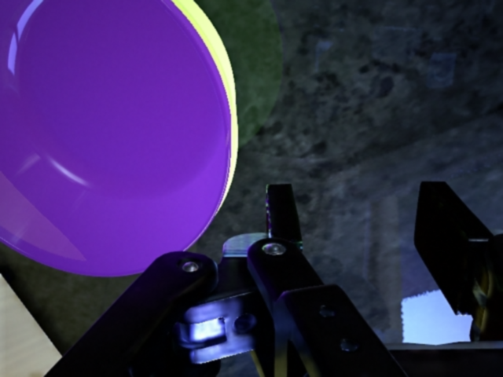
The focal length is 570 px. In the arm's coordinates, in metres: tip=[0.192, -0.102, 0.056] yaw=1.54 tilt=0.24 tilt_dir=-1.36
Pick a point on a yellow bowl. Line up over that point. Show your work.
Yellow bowl: at (218, 57)
Where the gripper would land: (360, 130)
Error right in the picture ~ -0.045 m
Error up in the picture ~ 0.040 m
Picture right, in the arm's axes = (cos(yaw), sin(yaw)) = (cos(1.54), sin(1.54)) = (0.031, 1.000)
Picture up, in the arm's axes = (-sin(yaw), cos(yaw)) = (-1.000, 0.031)
Move = error right * picture right + error up * picture up = -0.045 * (0.031, 1.000) + 0.040 * (-1.000, 0.031) = (-0.041, -0.044) m
New position = tip + move = (0.192, -0.102) + (-0.041, -0.044) = (0.151, -0.146) m
Distance to move = sqrt((-0.041)**2 + (-0.044)**2) = 0.060 m
Lined up to begin with (within 0.02 m)? 0.060 >= 0.02, so no
